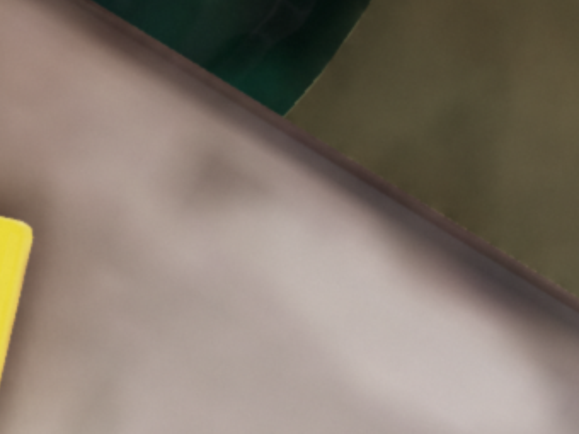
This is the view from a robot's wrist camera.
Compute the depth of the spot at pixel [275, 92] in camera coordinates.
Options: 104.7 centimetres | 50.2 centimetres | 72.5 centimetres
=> 72.5 centimetres
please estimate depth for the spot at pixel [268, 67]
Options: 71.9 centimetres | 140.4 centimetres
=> 71.9 centimetres
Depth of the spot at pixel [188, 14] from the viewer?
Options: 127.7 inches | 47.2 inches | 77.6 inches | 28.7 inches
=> 28.7 inches
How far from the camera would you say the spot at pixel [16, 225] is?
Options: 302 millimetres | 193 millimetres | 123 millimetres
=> 193 millimetres
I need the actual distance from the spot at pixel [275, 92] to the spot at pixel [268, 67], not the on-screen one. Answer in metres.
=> 0.014 metres
